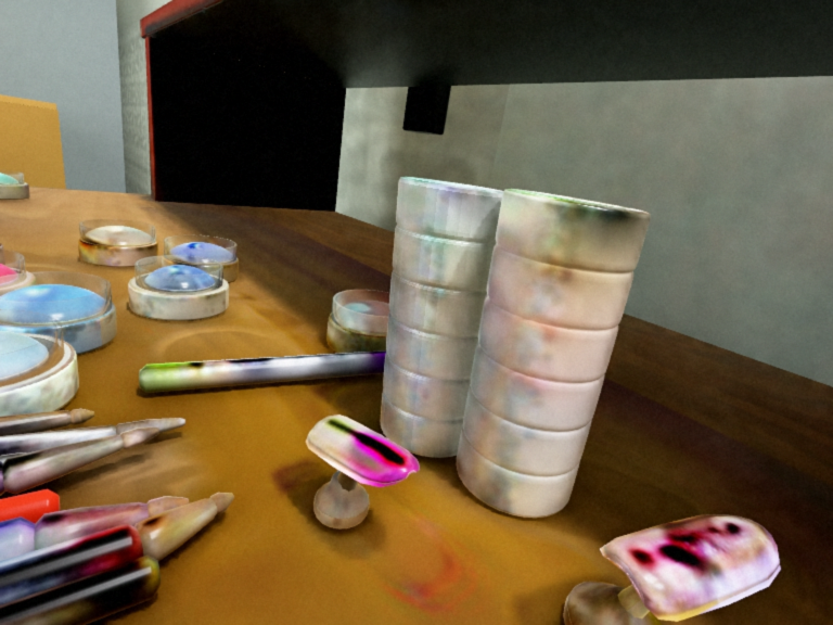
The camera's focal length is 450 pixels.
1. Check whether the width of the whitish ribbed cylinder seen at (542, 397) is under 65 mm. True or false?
True.
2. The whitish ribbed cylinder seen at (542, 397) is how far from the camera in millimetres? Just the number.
96
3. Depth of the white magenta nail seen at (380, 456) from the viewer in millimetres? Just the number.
86
